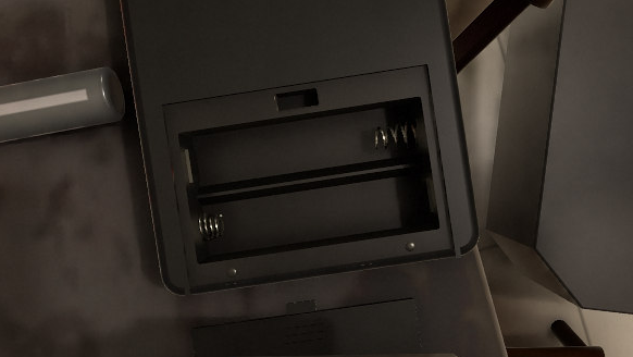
Q: I wonder if pixel (555, 49) is further away from the camera than the grey battery @ (58, 107).
A: yes
Q: distance camera pixel (114, 237)
A: approximately 165 millimetres
Q: Please tell me the depth of pixel (336, 265) as seen from the camera.
A: approximately 141 millimetres
Q: So how far away from us is pixel (528, 220) in this picture?
A: approximately 716 millimetres
Q: How much distance separates the camera from pixel (395, 262)?
A: approximately 139 millimetres
Q: How far does the camera sit from pixel (256, 175)?
A: approximately 156 millimetres
